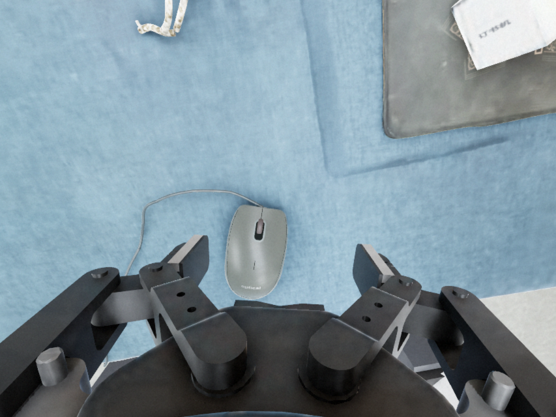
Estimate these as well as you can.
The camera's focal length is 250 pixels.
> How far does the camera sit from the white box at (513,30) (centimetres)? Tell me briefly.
Depth: 19.1 centimetres.
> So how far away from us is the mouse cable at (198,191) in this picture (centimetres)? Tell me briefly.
Its depth is about 24.3 centimetres.
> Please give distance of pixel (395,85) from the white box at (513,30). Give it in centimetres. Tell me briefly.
Approximately 8.3 centimetres.
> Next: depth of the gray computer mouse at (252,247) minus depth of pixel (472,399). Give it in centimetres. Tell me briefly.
It's 18.2 centimetres farther away.
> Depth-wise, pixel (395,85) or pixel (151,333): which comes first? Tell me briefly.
That's pixel (151,333).
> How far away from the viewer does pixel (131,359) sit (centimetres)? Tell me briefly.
Close to 45.1 centimetres.
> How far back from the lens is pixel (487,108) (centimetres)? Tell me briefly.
I'd say 24.6 centimetres.
